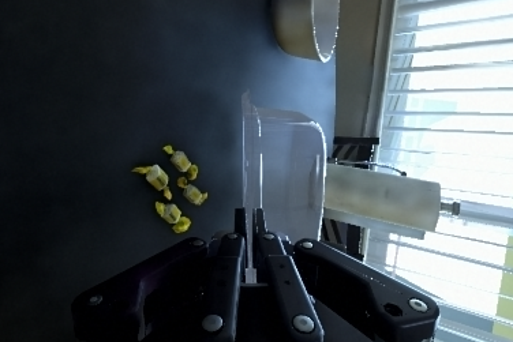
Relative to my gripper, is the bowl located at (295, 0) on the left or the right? Right
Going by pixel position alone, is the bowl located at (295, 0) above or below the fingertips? Above
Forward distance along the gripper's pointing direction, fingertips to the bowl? Roughly 231 mm
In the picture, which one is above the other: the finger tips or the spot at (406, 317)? The finger tips
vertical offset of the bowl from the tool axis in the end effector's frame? Up 210 mm
